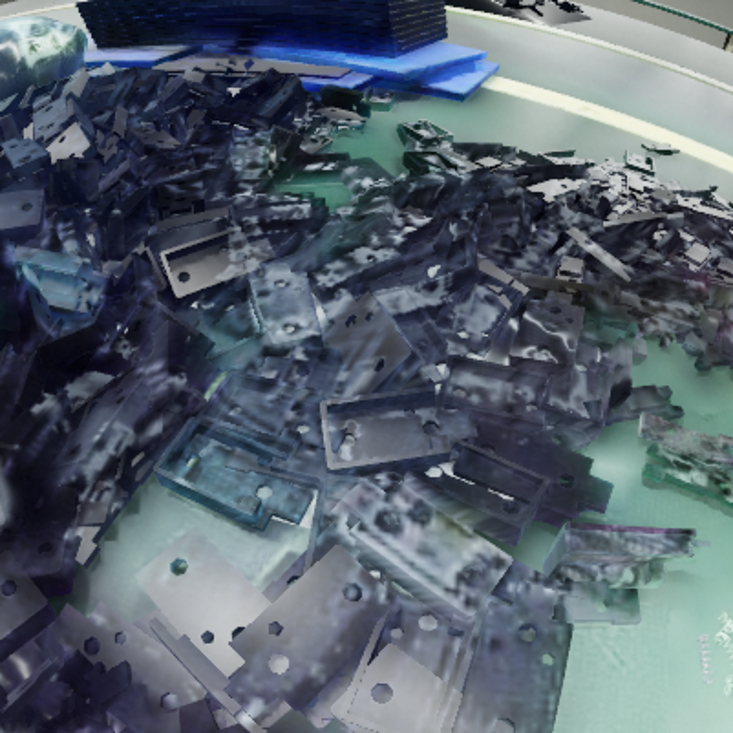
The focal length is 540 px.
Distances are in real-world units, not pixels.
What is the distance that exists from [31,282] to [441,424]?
0.426ft

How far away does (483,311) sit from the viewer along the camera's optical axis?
172 mm

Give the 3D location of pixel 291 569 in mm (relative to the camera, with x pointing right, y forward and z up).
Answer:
(-17, 107, -42)

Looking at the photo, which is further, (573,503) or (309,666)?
(573,503)

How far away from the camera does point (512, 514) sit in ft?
0.38

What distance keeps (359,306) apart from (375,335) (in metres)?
0.01

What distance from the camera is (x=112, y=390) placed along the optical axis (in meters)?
0.14

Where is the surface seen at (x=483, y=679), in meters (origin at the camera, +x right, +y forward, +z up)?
(0.021, 0.088, -0.059)

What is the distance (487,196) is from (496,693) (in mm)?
187

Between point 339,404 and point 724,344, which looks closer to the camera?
point 339,404

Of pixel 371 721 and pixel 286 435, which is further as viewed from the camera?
pixel 286 435

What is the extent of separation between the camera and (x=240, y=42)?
0.39 m

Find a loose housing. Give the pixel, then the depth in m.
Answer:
(209, 439), 0.135 m

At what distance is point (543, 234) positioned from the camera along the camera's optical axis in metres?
0.19

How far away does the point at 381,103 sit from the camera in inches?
12.41

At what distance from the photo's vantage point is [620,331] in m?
0.17

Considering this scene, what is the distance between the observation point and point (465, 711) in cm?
8.3

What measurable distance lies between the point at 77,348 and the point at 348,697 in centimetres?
11.0
